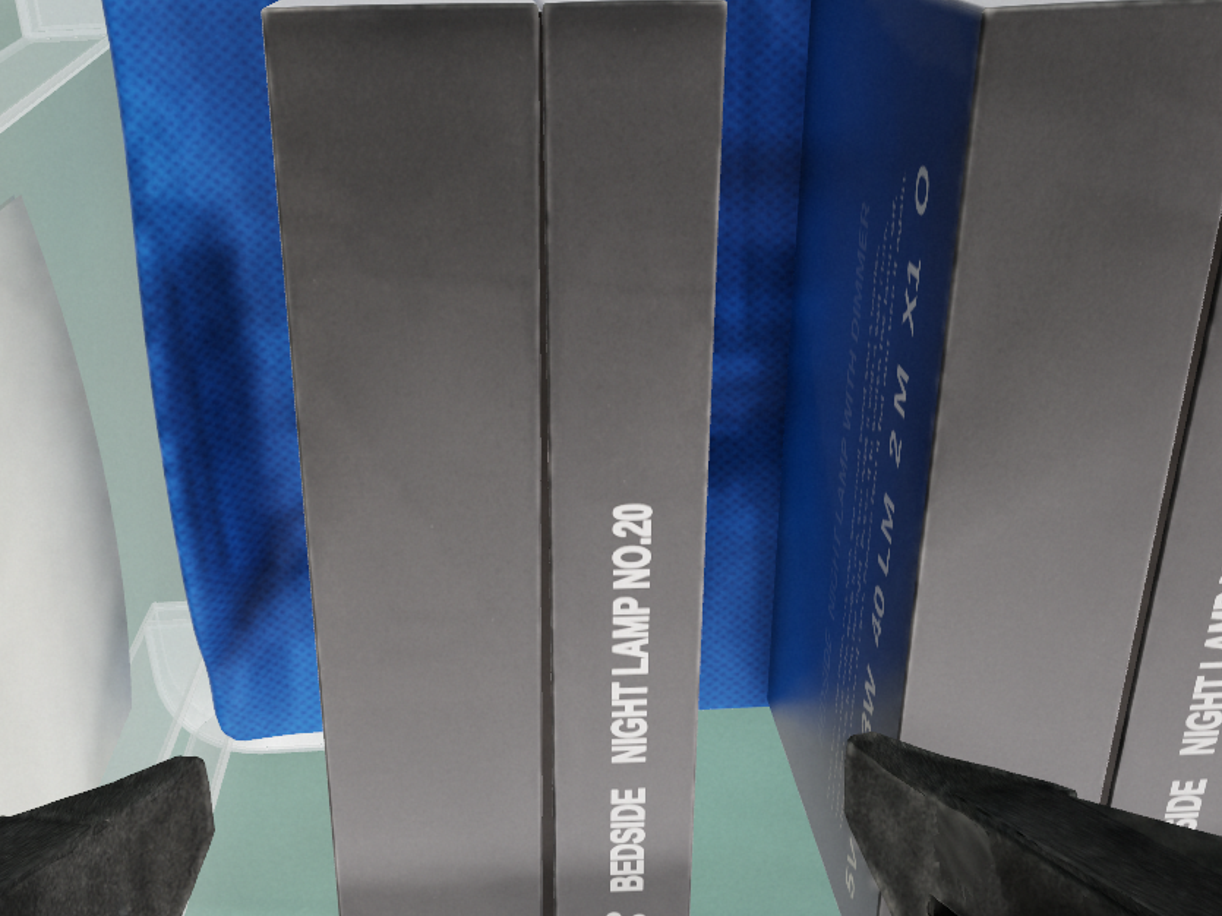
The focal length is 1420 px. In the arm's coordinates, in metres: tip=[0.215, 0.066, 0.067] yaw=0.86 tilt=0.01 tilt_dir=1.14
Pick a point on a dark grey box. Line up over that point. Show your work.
Dark grey box: at (455, 69)
Going straight down, the gripper lands at: (514, 617)
Offset right in the image ~ -0.005 m
Offset up in the image ~ 0.067 m
Image right, in the arm's axes = (cos(yaw), sin(yaw)) = (cos(0.86), sin(0.86)) = (0.652, 0.758)
Image up, in the arm's axes = (-sin(yaw), cos(yaw)) = (-0.758, 0.652)
Move = offset right * image right + offset up * image up = -0.005 * (0.652, 0.758) + 0.067 * (-0.758, 0.652) = (-0.054, 0.040) m
Goal = tip + move = (0.215, 0.066) + (-0.054, 0.040) = (0.161, 0.106) m
Length of the move = sqrt((-0.054)**2 + 0.040**2) = 0.067 m
Lined up already (within 0.02 m)? 0.067 >= 0.02, so no
